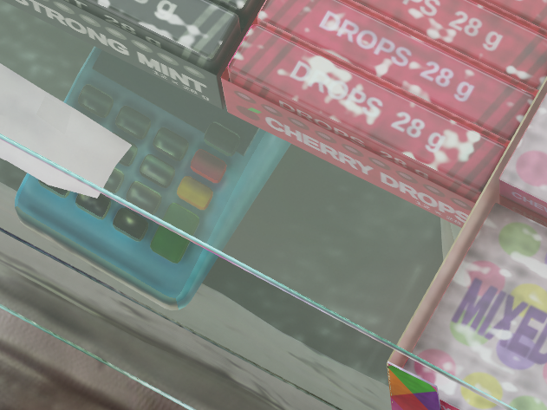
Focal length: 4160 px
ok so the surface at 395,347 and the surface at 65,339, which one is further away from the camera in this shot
The surface at 65,339.
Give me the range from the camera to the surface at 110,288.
1.41 meters.
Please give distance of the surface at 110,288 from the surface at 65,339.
0.12 meters.
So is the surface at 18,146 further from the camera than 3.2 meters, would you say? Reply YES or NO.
NO.
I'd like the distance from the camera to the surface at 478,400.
1.34 meters.
